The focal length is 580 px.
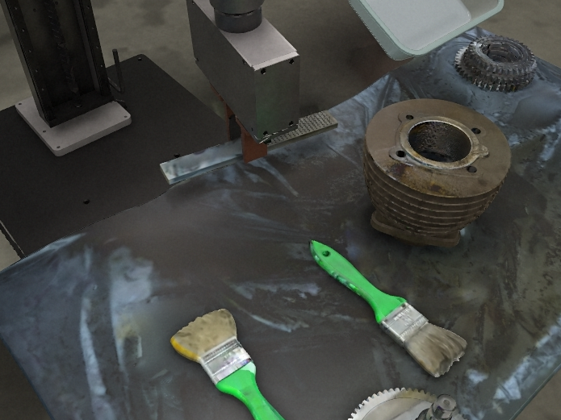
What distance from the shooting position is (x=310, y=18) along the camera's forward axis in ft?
7.320

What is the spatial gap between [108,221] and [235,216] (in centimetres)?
13.2

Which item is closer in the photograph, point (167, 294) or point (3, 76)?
point (167, 294)

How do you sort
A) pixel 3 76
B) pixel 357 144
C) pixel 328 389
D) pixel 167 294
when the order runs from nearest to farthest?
pixel 328 389 < pixel 167 294 < pixel 357 144 < pixel 3 76

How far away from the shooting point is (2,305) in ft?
1.754

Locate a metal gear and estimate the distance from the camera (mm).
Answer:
[528, 56], 784 mm

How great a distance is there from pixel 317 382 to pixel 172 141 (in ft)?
2.510

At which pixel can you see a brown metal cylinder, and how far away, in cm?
(446, 159), 58.1 cm

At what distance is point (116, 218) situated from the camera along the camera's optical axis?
61.0cm

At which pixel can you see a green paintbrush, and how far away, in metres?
[198,346], 0.498 metres

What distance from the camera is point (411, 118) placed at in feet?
1.844

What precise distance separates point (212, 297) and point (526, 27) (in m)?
2.104

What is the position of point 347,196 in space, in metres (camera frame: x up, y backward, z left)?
(0.015, -0.642, -0.073)

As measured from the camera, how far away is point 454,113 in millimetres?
566

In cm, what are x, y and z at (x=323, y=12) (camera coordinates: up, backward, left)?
(76.6, -226.6, -16.5)

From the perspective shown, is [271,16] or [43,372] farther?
[271,16]

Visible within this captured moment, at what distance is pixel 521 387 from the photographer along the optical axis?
49.8 centimetres

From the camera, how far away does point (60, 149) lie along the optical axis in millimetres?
1113

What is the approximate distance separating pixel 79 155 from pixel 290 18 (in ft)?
4.378

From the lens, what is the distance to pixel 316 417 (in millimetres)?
474
